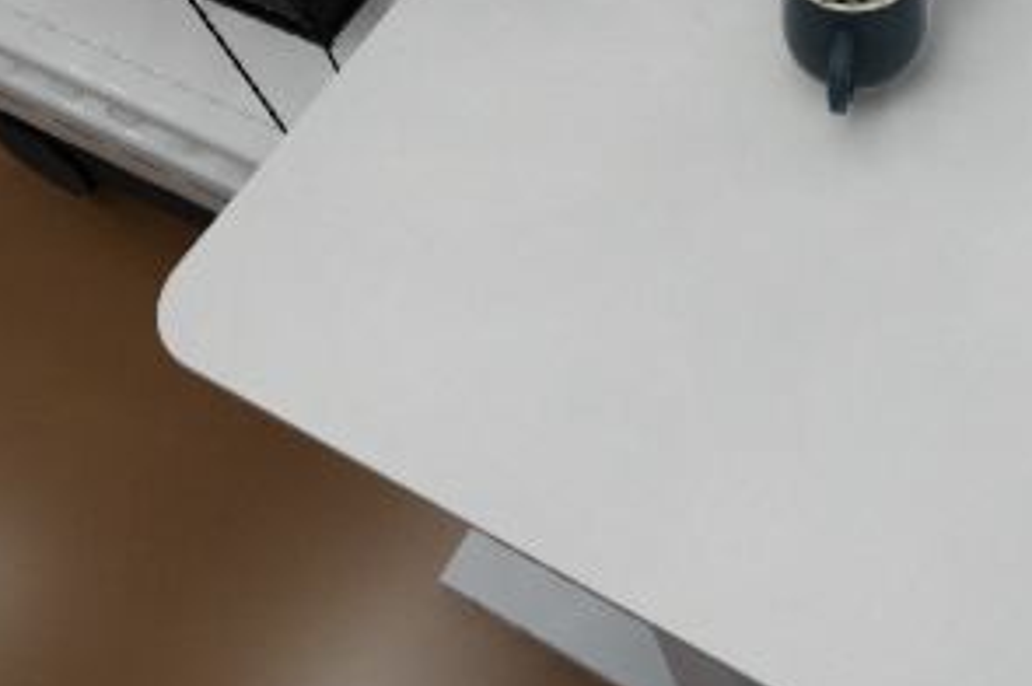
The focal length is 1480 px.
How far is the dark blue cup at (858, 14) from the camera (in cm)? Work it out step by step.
True span: about 9.1 cm
Edges: (780, 24), (930, 6)
Span in pixels = sqrt((930 - 780)^2 + (24 - 6)^2) = 151 px
Distance = focal length * true span / span in pixels = 1480 * 9.1 / 151 = 89.2 cm
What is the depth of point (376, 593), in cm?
155.3
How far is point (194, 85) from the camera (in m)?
1.510
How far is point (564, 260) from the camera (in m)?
0.887
